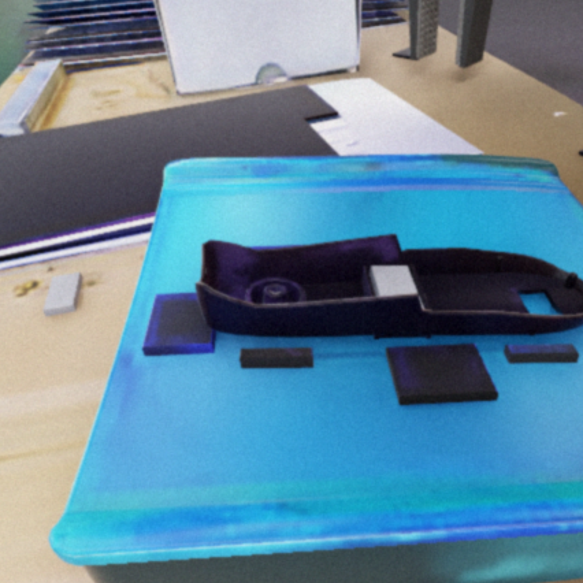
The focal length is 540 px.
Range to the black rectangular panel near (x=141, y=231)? around 22.6 cm
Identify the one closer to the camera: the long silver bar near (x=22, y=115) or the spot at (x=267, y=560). the spot at (x=267, y=560)
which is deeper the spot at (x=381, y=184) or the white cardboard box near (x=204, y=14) the white cardboard box near (x=204, y=14)
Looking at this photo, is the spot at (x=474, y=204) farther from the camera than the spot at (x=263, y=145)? nope
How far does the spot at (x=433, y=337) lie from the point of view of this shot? around 13.5 cm
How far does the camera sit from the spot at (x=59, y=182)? around 26.2 cm
